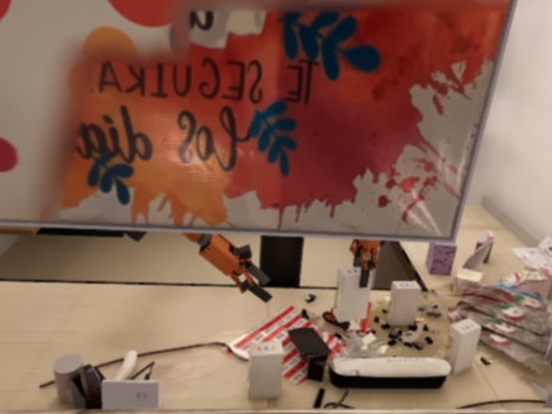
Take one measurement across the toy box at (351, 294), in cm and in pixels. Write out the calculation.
True size ≈ 14.8 cm
Edge pixels: (349, 321), (355, 267)
Apparent size = sqrt((355 - 349)^2 + (321 - 267)^2) = 54 px
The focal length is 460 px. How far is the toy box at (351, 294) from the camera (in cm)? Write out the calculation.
Distance from the camera = focal length * true size / apparent size = 460 * 14.8 / 54 = 126.1 cm
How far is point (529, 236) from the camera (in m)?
2.063
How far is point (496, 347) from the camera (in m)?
1.339
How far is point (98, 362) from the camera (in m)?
1.198
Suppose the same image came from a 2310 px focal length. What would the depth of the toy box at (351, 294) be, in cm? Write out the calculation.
Distance from the camera = focal length * true size / apparent size = 2310 * 14.8 / 54 = 633.1 cm
